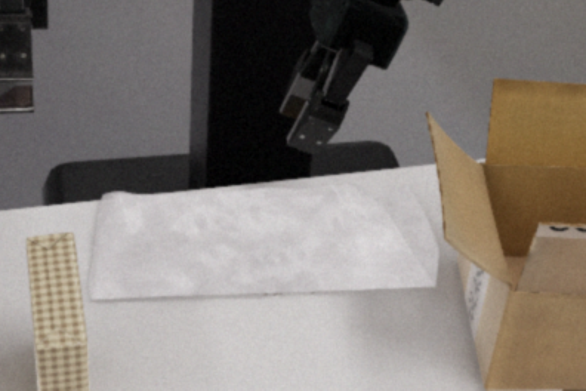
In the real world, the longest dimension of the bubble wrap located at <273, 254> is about 271 mm.
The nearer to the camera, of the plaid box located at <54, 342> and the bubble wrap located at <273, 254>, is the plaid box.
